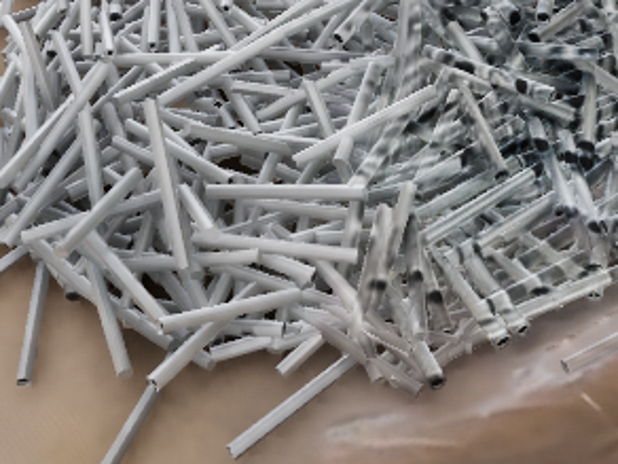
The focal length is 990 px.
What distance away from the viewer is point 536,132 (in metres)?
0.223

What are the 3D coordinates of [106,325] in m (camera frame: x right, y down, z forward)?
(-0.042, 0.020, 0.210)

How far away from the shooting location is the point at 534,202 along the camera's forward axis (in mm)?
215

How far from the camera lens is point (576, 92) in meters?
0.232

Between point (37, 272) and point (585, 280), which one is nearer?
point (585, 280)

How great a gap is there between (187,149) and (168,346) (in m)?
0.051

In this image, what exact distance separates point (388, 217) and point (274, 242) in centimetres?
2.5

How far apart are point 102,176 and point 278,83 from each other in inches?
2.04

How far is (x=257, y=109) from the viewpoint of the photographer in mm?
251

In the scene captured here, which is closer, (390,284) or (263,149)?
(390,284)

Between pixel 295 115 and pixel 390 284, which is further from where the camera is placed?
pixel 295 115

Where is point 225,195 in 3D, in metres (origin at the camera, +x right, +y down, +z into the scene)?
(-0.019, -0.008, 0.221)

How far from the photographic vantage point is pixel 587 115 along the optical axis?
8.95 inches

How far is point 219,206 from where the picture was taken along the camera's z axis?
227 millimetres

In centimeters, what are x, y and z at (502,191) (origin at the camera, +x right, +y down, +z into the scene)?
(4.3, -0.9, 21.7)

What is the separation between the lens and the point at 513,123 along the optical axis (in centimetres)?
22.4

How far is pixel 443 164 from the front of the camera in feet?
0.739

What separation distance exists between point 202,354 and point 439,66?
0.293 ft

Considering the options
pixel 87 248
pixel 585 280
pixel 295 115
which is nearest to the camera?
pixel 585 280

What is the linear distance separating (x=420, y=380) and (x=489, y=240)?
36 mm

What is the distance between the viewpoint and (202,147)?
0.243 metres

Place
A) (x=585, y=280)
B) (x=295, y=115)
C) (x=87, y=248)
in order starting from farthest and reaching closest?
1. (x=295, y=115)
2. (x=87, y=248)
3. (x=585, y=280)
